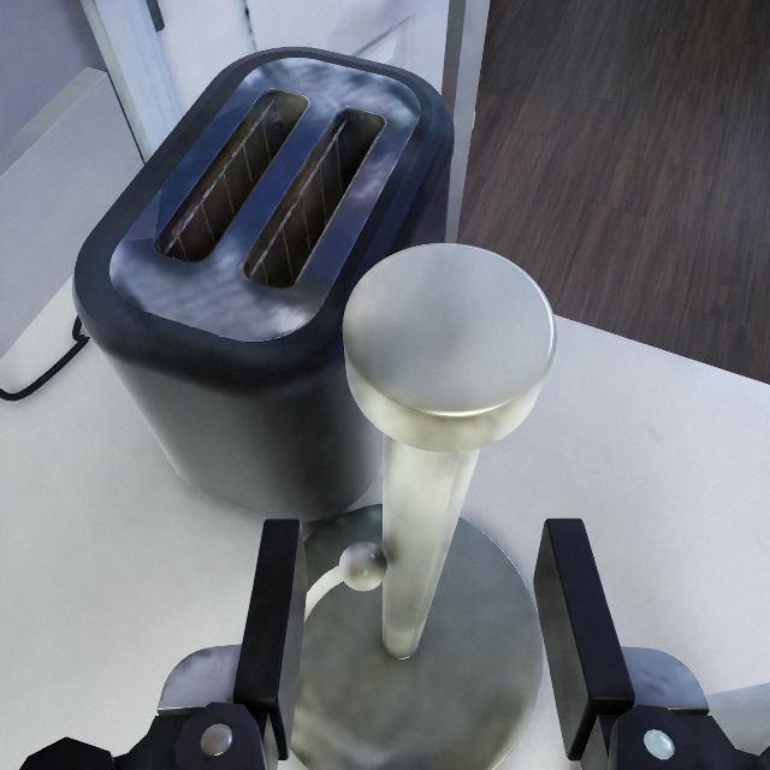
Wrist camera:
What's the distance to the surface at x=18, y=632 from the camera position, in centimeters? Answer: Looks like 40.4 cm.
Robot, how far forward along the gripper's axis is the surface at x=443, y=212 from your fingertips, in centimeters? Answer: About 29.4 cm.
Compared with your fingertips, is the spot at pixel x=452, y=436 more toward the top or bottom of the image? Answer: The spot at pixel x=452, y=436 is nearer the top of the image than the fingertips.
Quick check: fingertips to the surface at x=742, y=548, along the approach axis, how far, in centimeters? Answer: I'd say 19.4 cm.
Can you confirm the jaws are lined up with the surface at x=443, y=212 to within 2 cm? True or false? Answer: False.
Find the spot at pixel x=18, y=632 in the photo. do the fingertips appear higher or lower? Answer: In the photo, the fingertips appear higher than the spot at pixel x=18, y=632.
